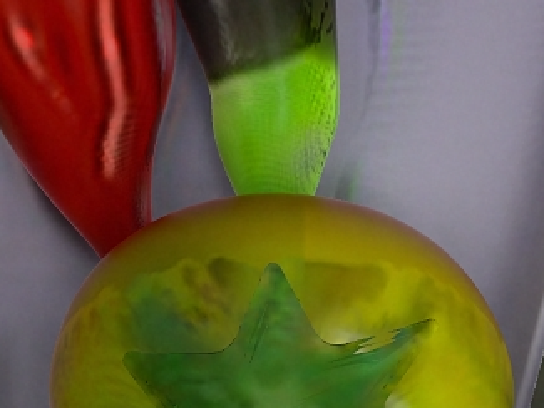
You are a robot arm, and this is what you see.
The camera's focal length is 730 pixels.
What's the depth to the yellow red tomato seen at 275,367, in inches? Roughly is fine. About 4 in.
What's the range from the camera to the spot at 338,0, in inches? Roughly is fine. I'd say 6 in.
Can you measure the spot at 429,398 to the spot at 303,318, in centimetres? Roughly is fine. Looks like 2 cm.
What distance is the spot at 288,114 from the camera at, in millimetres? Depth: 126 mm.
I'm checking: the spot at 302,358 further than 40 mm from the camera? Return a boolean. true
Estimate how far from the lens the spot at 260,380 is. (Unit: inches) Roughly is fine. Looks like 4 in.
